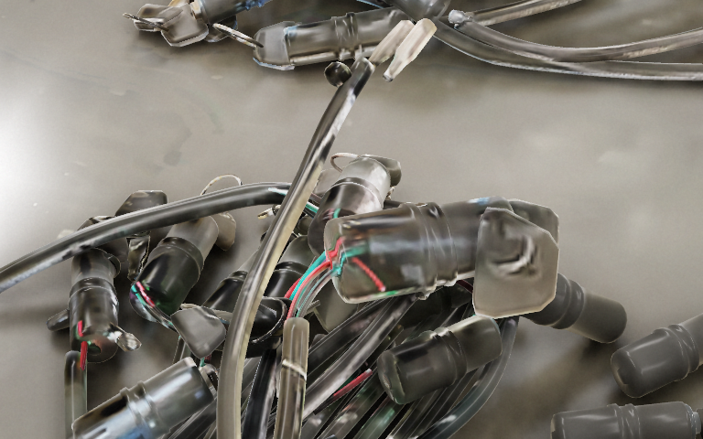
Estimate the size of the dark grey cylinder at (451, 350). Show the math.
Real span: about 5.3 cm
Endpoints: (382, 385), (498, 328)
Apparent span = sqrt((498 - 382)^2 + (385 - 328)^2) = 129 px
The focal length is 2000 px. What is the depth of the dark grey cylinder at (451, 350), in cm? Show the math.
Depth = focal length * real span / apparent span = 2000 * 5.3 / 129 = 82.2 cm
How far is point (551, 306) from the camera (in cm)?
83.1
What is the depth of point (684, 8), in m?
1.050
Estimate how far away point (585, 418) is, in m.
0.804
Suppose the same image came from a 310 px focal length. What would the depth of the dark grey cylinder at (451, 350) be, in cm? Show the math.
Depth = focal length * real span / apparent span = 310 * 5.3 / 129 = 12.7 cm
